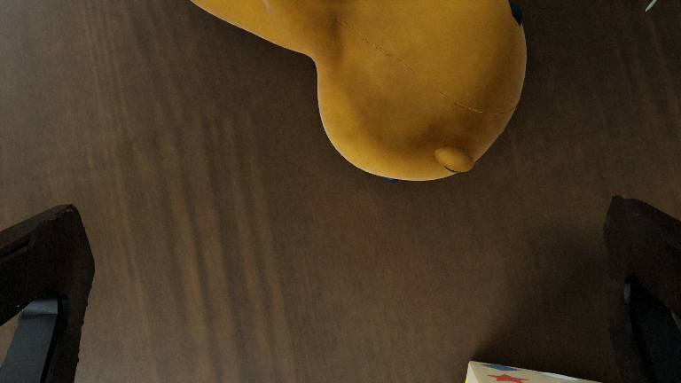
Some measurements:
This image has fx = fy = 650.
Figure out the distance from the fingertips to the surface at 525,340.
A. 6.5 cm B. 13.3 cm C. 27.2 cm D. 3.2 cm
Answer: B
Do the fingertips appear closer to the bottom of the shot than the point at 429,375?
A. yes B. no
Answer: B
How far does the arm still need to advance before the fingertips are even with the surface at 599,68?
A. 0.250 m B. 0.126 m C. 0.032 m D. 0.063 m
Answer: B
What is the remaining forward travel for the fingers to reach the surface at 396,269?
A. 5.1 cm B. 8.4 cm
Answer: B
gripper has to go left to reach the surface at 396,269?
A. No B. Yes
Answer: A
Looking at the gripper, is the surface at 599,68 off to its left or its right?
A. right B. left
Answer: A
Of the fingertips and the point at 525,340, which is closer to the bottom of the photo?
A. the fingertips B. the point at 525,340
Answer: B
